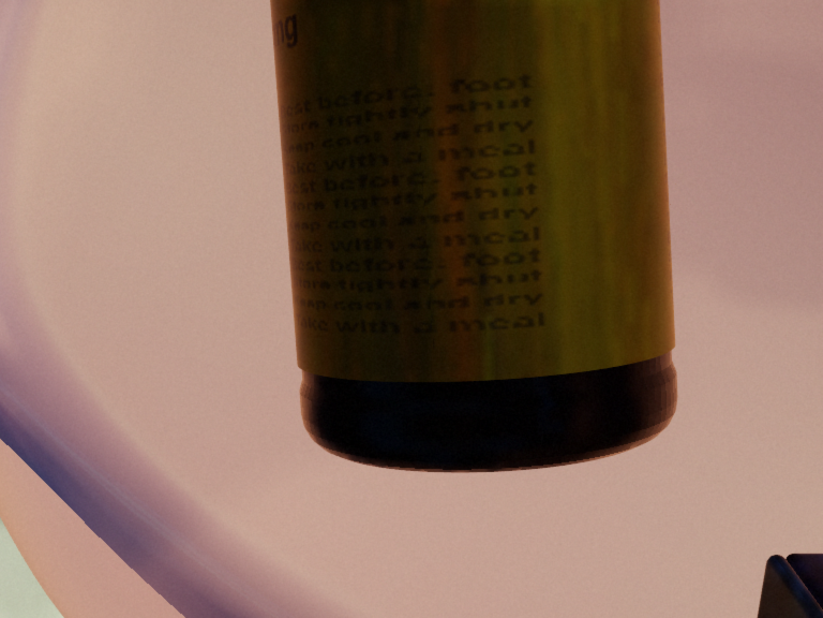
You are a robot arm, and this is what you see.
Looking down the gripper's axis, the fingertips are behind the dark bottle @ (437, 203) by 43 millimeters.
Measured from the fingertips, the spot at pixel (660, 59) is 86 millimeters away.
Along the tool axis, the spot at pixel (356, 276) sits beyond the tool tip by 46 millimeters.
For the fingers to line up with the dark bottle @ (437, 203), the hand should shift 24 millimeters right.
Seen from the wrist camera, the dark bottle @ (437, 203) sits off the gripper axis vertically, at 20 millimeters up.
